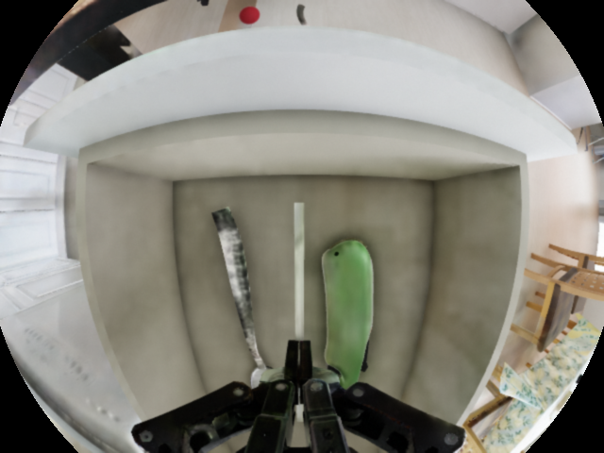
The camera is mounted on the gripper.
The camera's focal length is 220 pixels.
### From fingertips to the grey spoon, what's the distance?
Approximately 8.3 centimeters

